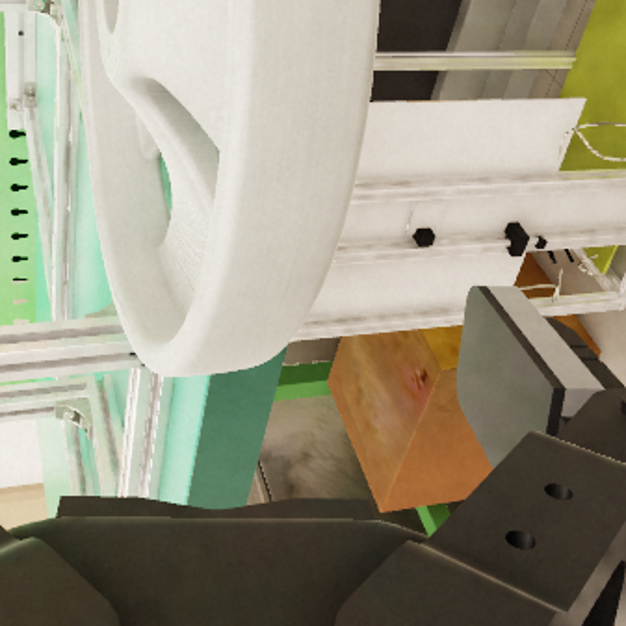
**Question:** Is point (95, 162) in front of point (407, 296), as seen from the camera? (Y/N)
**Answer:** Y

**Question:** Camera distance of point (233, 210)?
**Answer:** 0.222 m

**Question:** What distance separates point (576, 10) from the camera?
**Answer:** 1.418 m

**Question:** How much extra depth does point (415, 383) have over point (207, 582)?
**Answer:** 1.364 m

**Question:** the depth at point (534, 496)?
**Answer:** 0.086 m

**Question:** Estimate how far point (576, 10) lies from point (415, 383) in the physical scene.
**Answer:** 0.630 m

